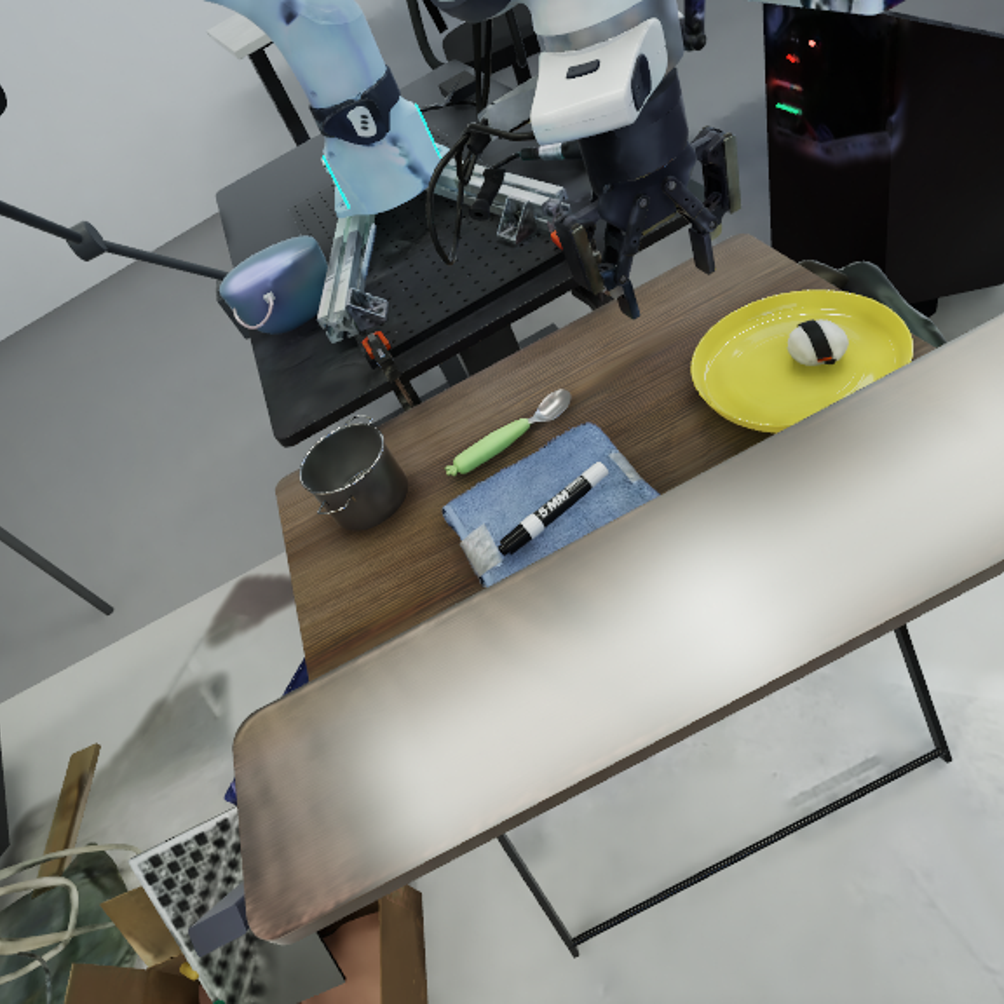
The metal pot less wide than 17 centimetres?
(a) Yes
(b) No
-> (a)
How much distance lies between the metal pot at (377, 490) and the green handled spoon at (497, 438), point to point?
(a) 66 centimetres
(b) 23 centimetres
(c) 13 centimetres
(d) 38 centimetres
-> (c)
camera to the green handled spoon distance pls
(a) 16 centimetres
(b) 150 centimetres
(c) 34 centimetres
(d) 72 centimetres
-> (d)
